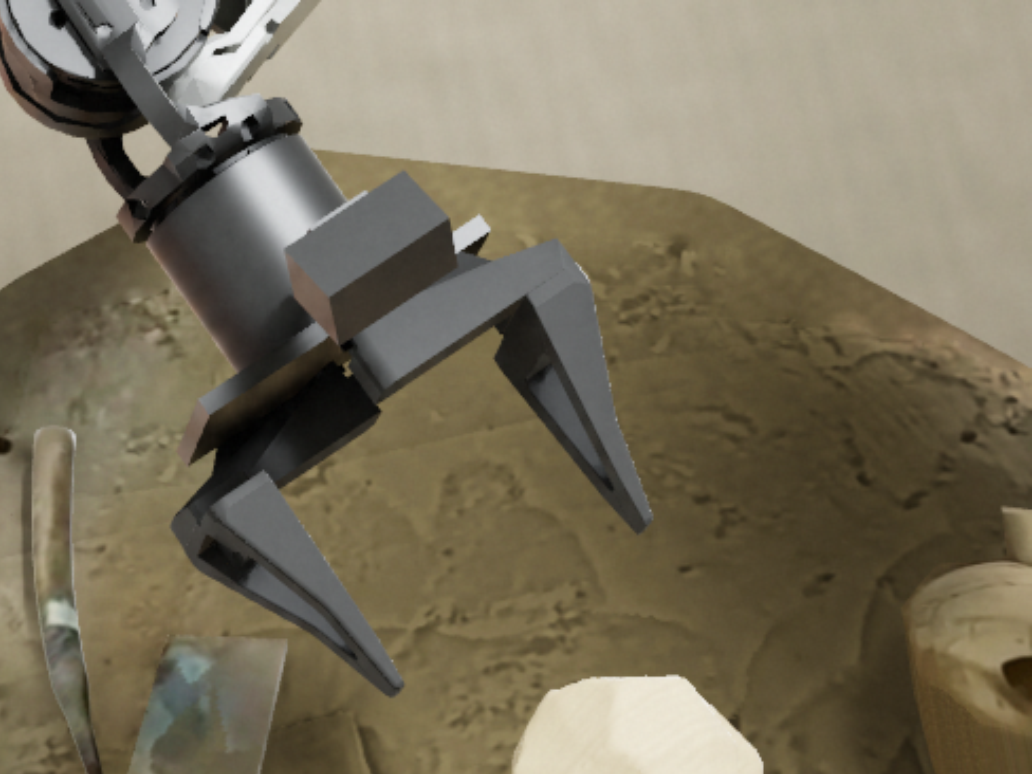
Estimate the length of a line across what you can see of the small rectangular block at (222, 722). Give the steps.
True size ≈ 4.2 cm
Opposite edges: (146, 706), (268, 732)
Size in the image = √((268 − 146)² + (732 − 706)²) = 125 px
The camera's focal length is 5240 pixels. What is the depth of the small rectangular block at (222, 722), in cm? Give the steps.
Depth = focal length × true size ÷ size in the image = 5240 × 4.2 ÷ 125 = 176.1 cm
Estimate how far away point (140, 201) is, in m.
1.561
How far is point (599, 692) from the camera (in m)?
1.546
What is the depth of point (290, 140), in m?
1.559
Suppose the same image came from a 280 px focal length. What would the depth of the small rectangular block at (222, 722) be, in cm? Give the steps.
Depth = focal length × true size ÷ size in the image = 280 × 4.2 ÷ 125 = 9.4 cm
